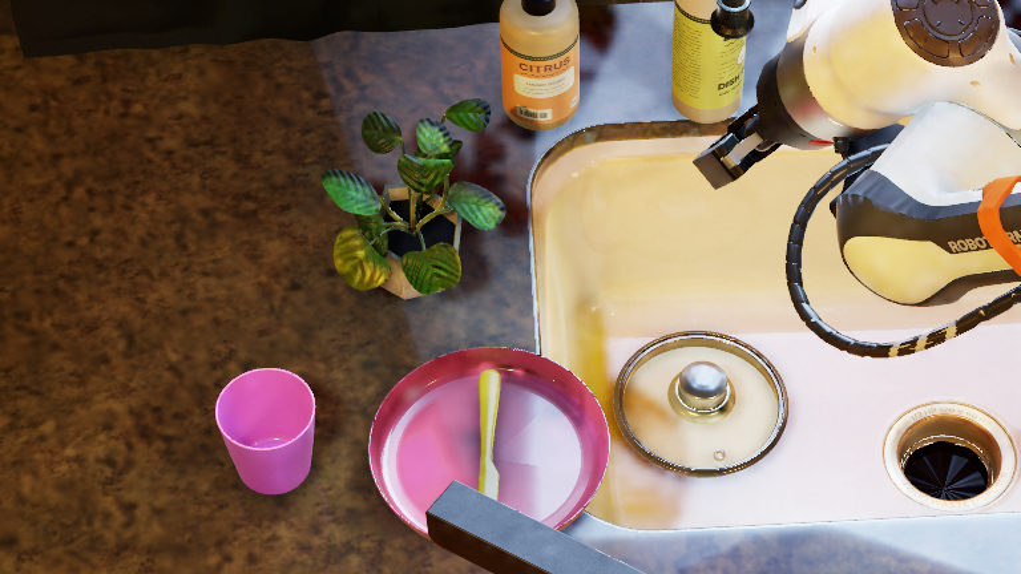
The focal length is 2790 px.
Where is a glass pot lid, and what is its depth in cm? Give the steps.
Position in the image: (742, 413)
Endpoints: (613, 404), (788, 404)
Span in the image = 788 − 613 = 175 px
Physical span ≈ 15.5 cm
Depth = focal length × physical span / span in the image = 2790 × 15.5 / 175 = 247.1 cm
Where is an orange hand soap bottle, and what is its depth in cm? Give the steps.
Position in the image: (533, 84)
Endpoints: (501, 65), (579, 65)
Span in the image = 579 − 501 = 78 px
Physical span ≈ 6.5 cm
Depth = focal length × physical span / span in the image = 2790 × 6.5 / 78 = 232.5 cm
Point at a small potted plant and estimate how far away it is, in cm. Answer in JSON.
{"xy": [430, 258], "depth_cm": 219.6}
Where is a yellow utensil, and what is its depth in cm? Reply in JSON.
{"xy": [488, 376], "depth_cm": 221.9}
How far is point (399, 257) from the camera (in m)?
2.230
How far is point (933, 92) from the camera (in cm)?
176.9
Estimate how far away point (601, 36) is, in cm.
245.3
